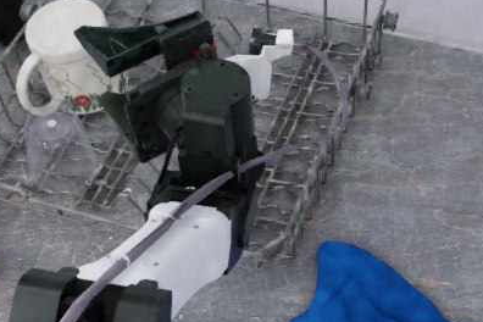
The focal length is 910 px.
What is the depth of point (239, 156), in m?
0.78
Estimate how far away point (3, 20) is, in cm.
126.5
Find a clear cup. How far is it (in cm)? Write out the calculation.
Position in the image: (66, 149)
Endpoints: (52, 103), (67, 191)
Size in pixels = √((67 − 52)² + (191 − 103)²) = 89 px
Physical size ≈ 11.1 cm
Distance = focal length × physical size / size in pixels = 910 × 11.1 / 89 = 113.5 cm
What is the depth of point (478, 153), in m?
1.17
